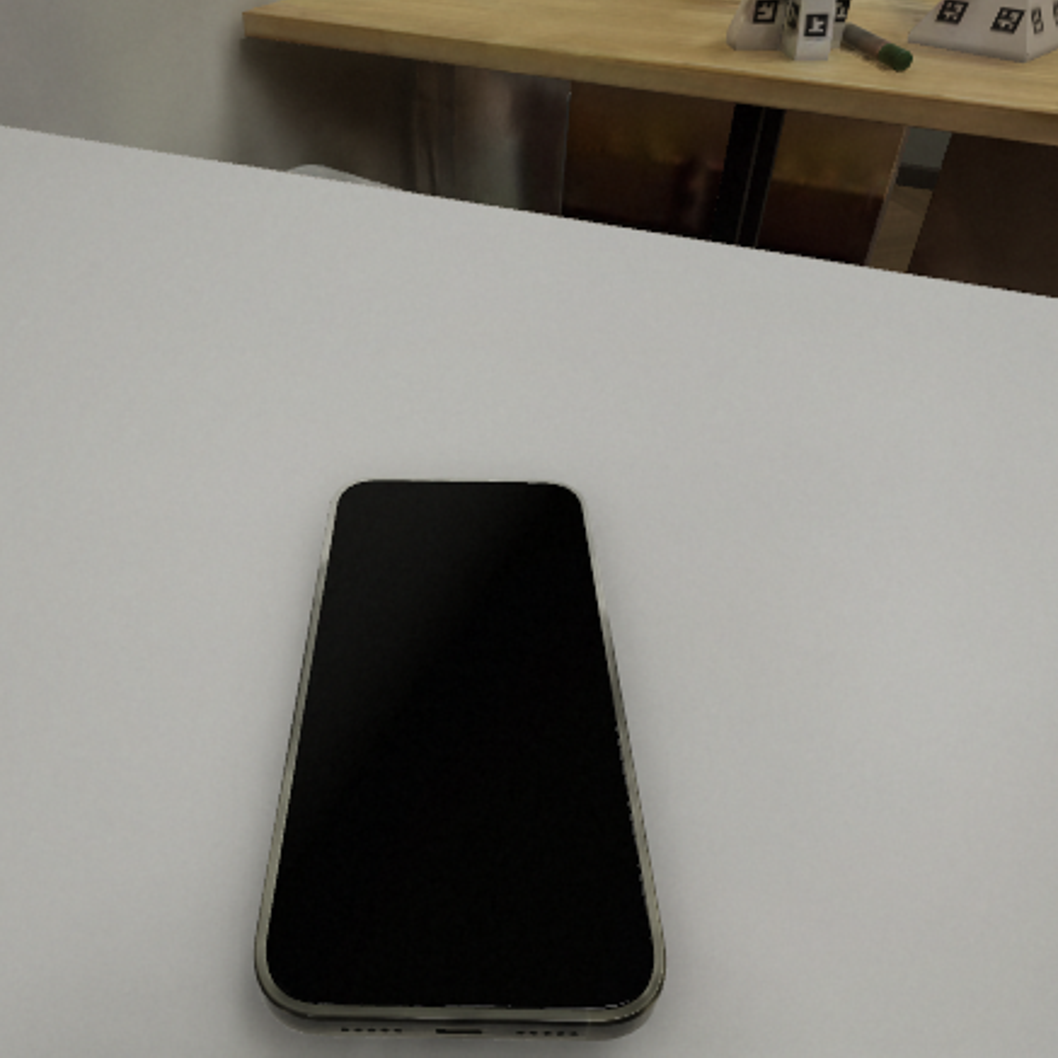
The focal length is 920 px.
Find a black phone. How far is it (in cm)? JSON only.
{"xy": [507, 814], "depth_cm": 18.7}
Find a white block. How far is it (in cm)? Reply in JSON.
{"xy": [974, 10], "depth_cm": 96.8}
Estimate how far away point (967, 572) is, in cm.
25.7
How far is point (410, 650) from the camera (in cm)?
22.1
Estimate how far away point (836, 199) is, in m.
1.670
